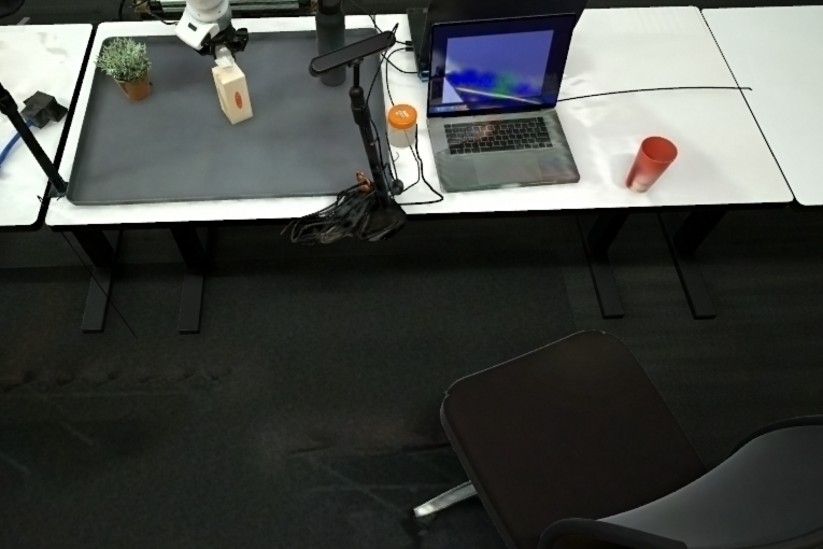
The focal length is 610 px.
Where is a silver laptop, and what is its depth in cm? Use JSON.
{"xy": [509, 67], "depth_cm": 154.2}
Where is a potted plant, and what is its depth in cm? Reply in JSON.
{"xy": [126, 68], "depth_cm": 159.6}
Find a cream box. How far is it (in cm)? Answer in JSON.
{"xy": [235, 107], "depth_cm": 159.0}
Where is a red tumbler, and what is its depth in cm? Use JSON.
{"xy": [652, 163], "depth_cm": 140.4}
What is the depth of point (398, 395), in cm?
204.5
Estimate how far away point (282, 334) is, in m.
2.16
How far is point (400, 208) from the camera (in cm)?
145.3
